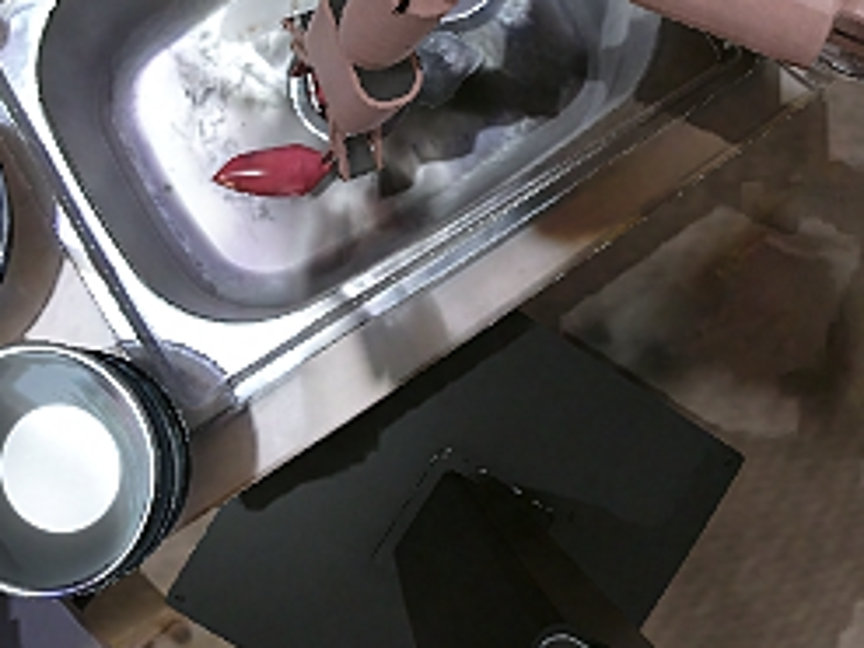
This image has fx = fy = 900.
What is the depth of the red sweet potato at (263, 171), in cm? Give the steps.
Physical size ≈ 9.4 cm
Edges: (216, 171), (327, 171)
Size in pixels = 327 − 216 = 111 px
Distance from the camera = focal length × physical size / size in pixels = 900 × 9.4 / 111 = 76.2 cm
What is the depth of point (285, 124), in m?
0.79
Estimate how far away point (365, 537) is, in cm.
110.1
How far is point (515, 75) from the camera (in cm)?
80.3
